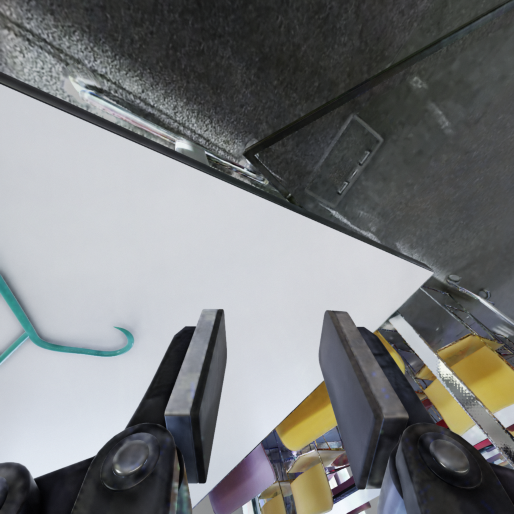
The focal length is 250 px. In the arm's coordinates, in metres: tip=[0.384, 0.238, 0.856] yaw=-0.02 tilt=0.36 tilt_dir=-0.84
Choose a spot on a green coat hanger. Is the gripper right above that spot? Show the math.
Green coat hanger: at (14, 303)
Spot straight below the gripper: (187, 99)
Offset right in the image: about -0.218 m
Offset up in the image: about -0.122 m
Image right, in the arm's axes = (cos(yaw), sin(yaw)) = (cos(-0.02), sin(-0.02)) = (1.000, -0.020)
Image up, in the arm's axes = (-sin(yaw), cos(yaw)) = (0.020, 1.000)
Move = offset right * image right + offset up * image up = -0.218 * (1.000, -0.020) + (-0.122) * (0.020, 1.000) = (-0.220, -0.118) m
Goal = tip + move = (0.384, 0.238) + (-0.220, -0.118) = (0.164, 0.120) m
Distance to move = sqrt((-0.220)^2 + (-0.118)^2) = 0.250 m
Lined up (within 0.02 m)? 0.250 >= 0.02, so no
